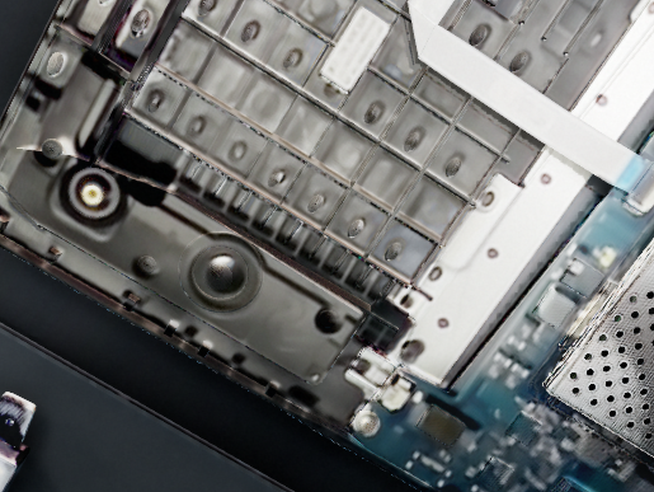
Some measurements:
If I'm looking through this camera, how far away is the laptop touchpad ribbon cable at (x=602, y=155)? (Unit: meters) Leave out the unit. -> 0.120
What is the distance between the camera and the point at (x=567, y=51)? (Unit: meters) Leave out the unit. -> 0.118
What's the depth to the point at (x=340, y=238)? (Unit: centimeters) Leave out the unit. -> 12.6
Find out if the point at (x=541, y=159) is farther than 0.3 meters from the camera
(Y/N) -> N
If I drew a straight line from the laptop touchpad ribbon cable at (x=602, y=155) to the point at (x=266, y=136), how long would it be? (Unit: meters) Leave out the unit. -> 0.072
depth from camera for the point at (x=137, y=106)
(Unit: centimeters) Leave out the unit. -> 11.8
